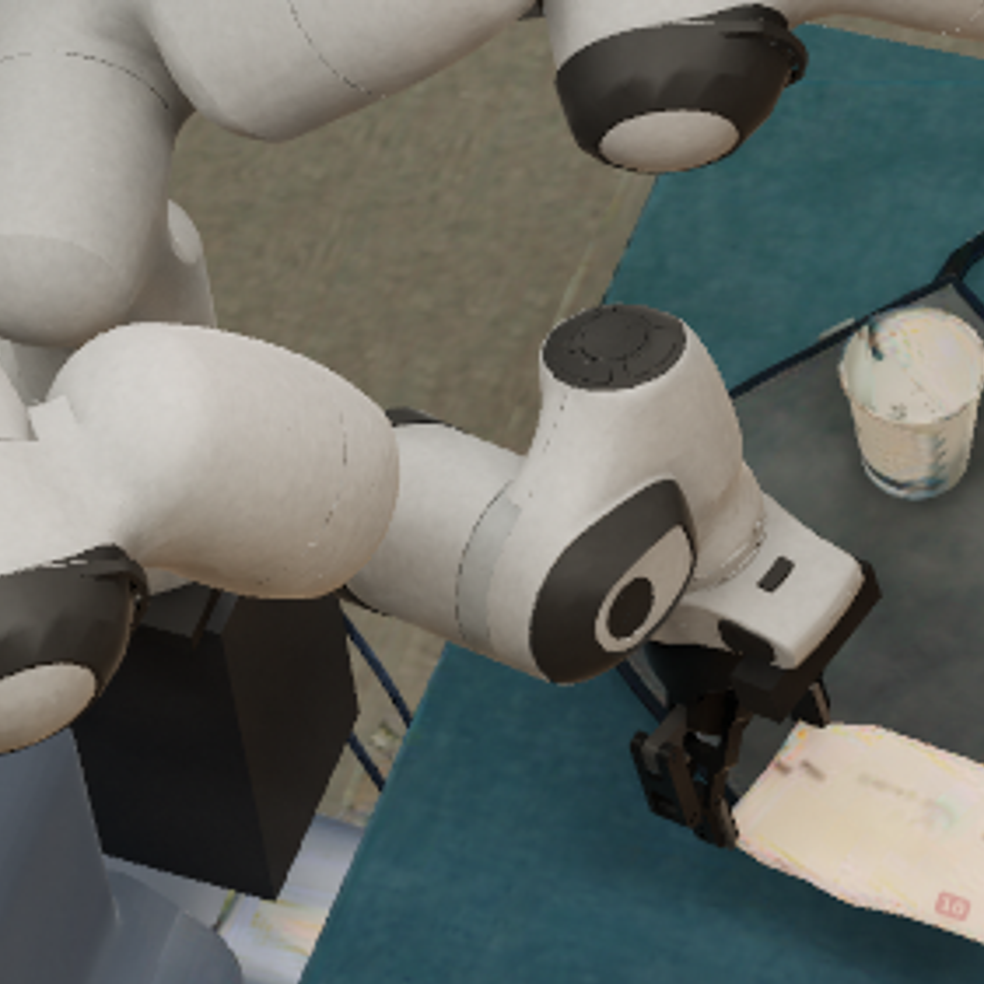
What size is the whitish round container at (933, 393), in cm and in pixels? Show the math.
Physical size ≈ 10.9 cm
Edges: (913, 305), (913, 500)
Apparent size = 500 - 305 = 195 px
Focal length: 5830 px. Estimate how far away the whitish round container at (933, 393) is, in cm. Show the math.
Depth = focal length * physical size / apparent size = 5830 * 10.9 / 195 = 325.9 cm
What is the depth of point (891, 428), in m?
3.155
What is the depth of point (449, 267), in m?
4.216
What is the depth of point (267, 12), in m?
2.828
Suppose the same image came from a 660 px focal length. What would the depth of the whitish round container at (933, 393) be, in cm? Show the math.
Depth = focal length * physical size / apparent size = 660 * 10.9 / 195 = 36.9 cm
